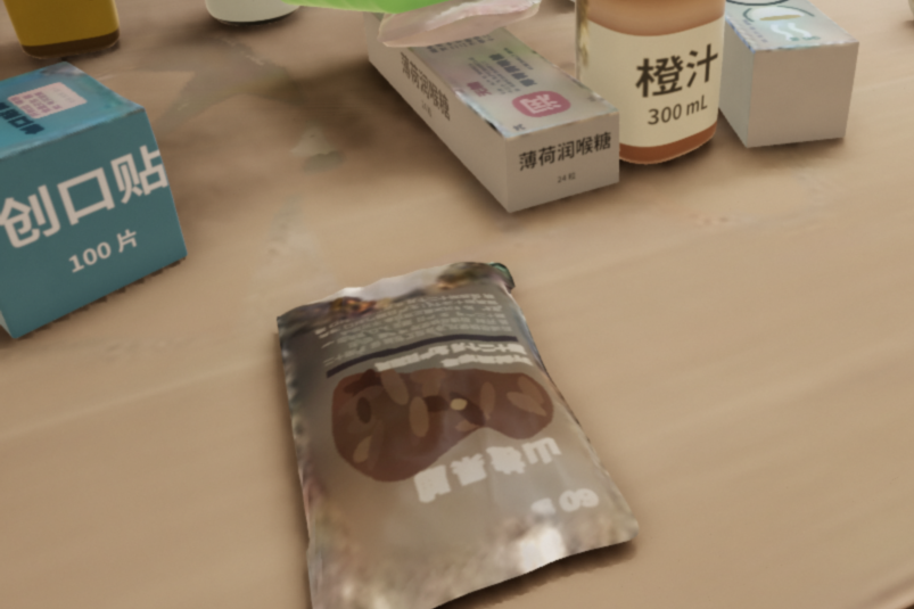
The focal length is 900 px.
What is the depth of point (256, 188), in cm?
44.2
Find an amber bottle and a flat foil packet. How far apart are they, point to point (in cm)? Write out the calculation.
Amber bottle: at (676, 57), depth ≈ 42.6 cm
Flat foil packet: at (422, 478), depth ≈ 26.5 cm
Offset in the image plane ≈ 17.2 cm
Depth offset = 42.6 - 26.5 = 16.1 cm
Total distance = √(offset in the image plane² + depth offset²) = √(17.2² + 16.1²) = 23.6 cm
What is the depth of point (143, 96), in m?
0.535
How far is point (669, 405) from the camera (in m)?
0.313
